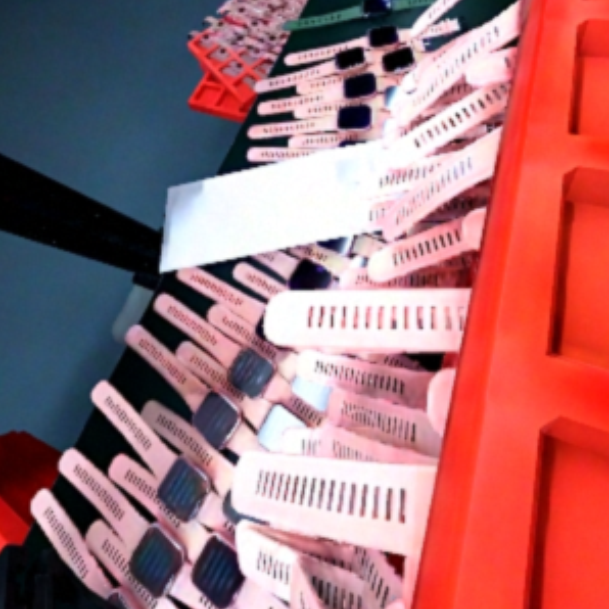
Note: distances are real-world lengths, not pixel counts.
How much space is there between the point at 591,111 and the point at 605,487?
11.6 cm

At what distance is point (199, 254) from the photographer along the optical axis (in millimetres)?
471

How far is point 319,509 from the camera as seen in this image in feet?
0.520

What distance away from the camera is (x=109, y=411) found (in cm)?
47.9

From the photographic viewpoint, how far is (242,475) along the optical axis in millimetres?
201

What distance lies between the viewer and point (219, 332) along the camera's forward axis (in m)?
0.451

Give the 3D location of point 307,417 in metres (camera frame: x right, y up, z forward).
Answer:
(0.008, -0.085, 0.415)

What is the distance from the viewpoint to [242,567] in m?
0.295

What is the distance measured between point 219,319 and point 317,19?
1.414 feet

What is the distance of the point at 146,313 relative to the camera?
486 millimetres

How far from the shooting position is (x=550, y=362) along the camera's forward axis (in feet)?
0.321

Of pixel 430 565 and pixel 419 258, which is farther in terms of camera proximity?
pixel 419 258

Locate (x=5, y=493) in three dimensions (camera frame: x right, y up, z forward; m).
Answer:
(-0.400, -0.217, 0.713)

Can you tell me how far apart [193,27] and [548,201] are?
6.669ft

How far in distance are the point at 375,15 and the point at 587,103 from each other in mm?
458

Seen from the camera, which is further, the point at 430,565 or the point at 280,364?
the point at 280,364
